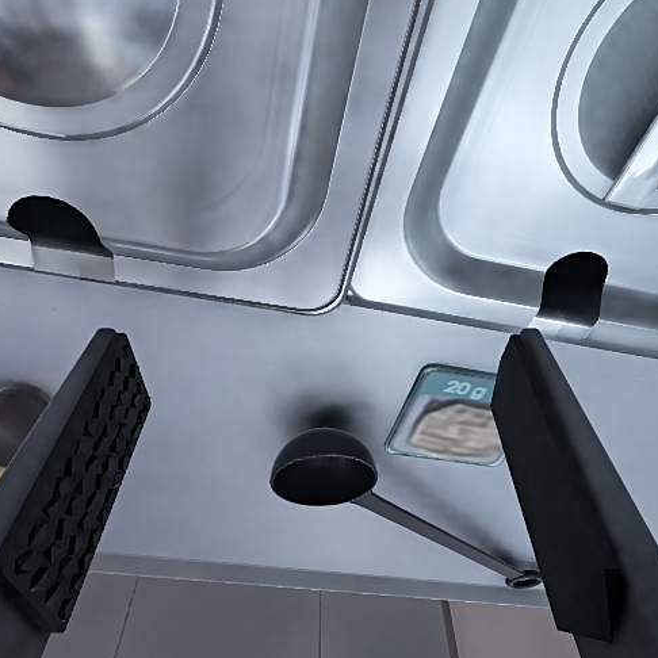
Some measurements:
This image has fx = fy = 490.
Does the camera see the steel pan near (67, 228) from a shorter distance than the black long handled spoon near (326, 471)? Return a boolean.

true

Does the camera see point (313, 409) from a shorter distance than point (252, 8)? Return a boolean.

false

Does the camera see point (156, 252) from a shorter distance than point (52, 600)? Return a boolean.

false

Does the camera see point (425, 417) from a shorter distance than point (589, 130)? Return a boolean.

false

